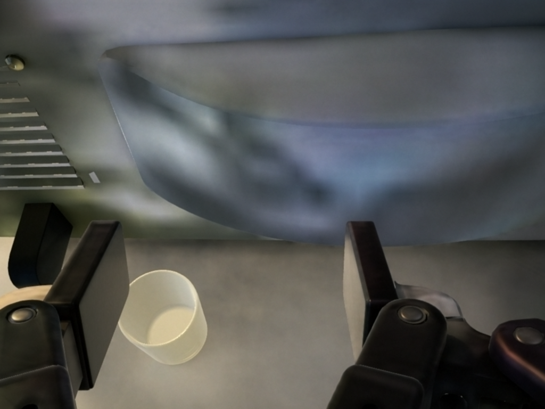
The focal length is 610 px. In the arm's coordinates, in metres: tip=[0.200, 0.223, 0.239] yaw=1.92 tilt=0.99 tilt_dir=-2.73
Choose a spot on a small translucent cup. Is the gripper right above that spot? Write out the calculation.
Small translucent cup: pixel (175, 326)
Where the gripper would land: (287, 403)
Gap right in the picture ~ -0.058 m
Gap up in the picture ~ 0.041 m
Picture right, in the arm's axes = (cos(yaw), sin(yaw)) = (cos(1.92), sin(1.92)) = (-0.342, 0.940)
Picture up, in the arm's axes = (-sin(yaw), cos(yaw)) = (-0.940, -0.342)
Move = gap right * picture right + gap up * picture up = -0.058 * (-0.342, 0.940) + 0.041 * (-0.940, -0.342) = (-0.019, -0.069) m
Target = tip + move = (0.200, 0.223) + (-0.019, -0.069) = (0.181, 0.154) m
Length of the move = sqrt((-0.019)**2 + (-0.069)**2) = 0.072 m
Lined up (within 0.02 m)? 0.072 >= 0.02, so no
